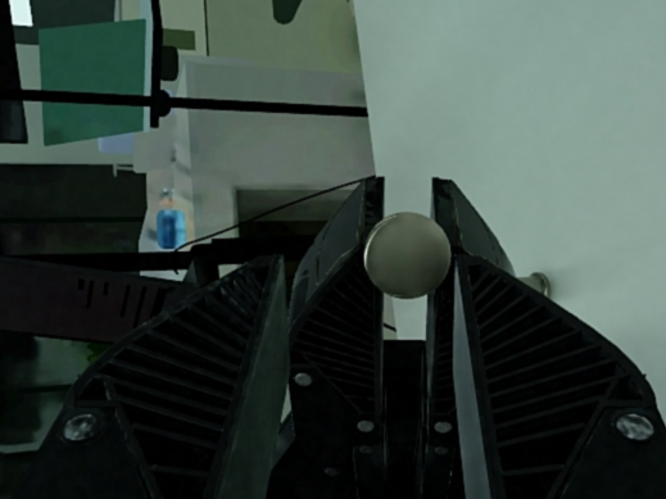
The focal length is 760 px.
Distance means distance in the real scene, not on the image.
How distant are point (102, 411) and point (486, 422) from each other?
5.1 cm

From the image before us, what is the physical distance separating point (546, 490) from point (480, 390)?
17 mm

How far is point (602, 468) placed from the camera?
0.295 feet

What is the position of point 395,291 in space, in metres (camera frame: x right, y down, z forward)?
(0.013, 0.009, 0.156)

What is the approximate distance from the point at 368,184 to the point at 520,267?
1.175ft

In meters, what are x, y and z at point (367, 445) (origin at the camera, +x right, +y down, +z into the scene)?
(0.010, 0.055, 0.212)

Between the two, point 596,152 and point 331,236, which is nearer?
point 331,236

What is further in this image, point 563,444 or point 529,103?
point 529,103

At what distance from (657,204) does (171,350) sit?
0.34 m

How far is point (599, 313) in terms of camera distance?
43.6 cm

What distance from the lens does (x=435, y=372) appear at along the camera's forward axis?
0.625 feet

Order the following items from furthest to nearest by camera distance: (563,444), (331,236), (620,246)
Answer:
1. (620,246)
2. (331,236)
3. (563,444)

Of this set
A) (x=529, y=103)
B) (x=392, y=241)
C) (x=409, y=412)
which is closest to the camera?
(x=392, y=241)

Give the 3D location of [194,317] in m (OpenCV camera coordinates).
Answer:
(-0.022, 0.011, 0.125)

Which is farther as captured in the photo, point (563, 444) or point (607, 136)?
point (607, 136)

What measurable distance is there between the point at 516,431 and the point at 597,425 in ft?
0.04

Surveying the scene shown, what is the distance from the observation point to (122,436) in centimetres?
10.0

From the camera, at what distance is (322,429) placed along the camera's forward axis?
8.19 inches

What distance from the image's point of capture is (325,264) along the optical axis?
179 millimetres

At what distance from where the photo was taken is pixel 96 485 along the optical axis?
0.09 metres

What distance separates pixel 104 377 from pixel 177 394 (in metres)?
0.01

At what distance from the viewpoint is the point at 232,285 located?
13.3 cm

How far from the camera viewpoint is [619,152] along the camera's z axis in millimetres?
415
